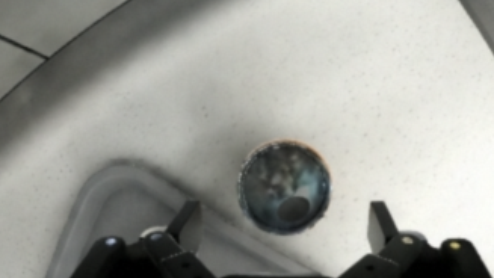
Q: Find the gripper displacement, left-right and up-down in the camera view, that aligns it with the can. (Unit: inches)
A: right by 0.4; up by 0.3
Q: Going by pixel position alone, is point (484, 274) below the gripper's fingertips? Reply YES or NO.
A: YES
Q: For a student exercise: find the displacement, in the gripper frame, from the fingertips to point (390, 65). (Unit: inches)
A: right by 3.5; up by 2.6; forward by 5.7
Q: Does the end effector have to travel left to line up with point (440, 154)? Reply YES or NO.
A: NO
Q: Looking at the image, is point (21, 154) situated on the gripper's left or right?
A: left
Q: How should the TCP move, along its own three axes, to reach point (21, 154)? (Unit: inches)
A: left by 11.4; down by 0.4; forward by 4.6
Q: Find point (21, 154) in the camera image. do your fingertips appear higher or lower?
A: lower
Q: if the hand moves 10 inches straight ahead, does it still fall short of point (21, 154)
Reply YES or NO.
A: NO
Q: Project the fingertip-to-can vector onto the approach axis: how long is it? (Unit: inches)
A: 0.6
